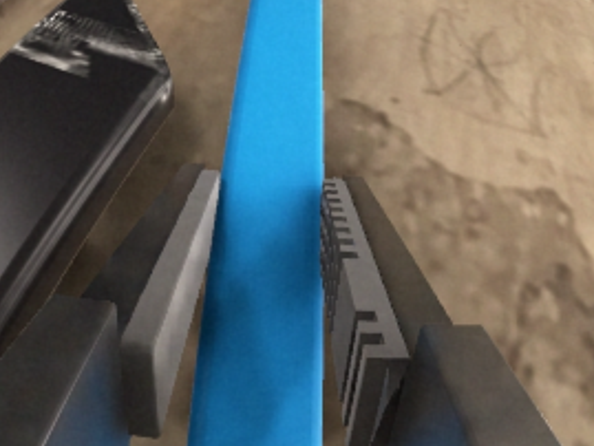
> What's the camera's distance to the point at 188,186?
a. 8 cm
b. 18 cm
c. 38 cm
a
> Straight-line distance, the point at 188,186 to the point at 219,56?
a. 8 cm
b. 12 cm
a
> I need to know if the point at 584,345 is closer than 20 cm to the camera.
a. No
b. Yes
b
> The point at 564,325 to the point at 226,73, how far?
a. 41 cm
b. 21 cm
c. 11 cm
c
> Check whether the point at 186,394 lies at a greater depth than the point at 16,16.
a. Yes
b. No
b
